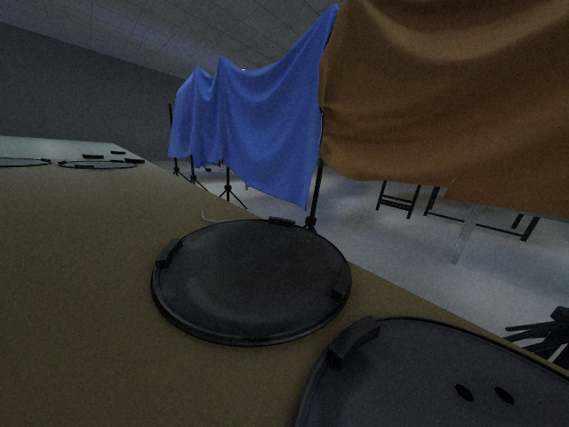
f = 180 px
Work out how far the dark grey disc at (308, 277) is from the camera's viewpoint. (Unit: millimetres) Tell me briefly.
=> Maybe 178 mm.
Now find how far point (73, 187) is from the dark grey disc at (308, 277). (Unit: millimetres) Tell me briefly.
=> That's roughly 536 mm.
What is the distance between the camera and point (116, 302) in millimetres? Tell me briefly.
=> About 135 mm.
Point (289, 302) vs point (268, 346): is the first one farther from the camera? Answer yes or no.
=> Yes
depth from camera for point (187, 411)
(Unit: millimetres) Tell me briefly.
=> Estimated at 84 mm.
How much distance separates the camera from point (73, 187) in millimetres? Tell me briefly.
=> 386 mm or so.
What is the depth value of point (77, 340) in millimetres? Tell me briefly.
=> Close to 108 mm.
